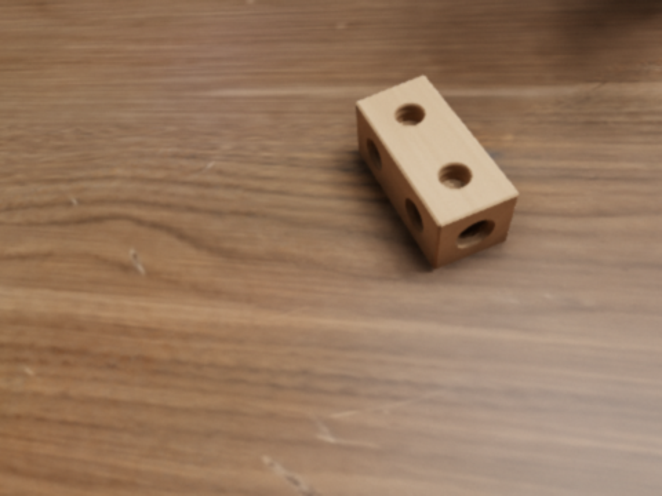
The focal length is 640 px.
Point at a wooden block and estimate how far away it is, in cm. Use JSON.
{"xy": [475, 219], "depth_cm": 19.4}
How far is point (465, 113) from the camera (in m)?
0.24
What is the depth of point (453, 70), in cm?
25.8
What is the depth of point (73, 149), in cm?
27.7
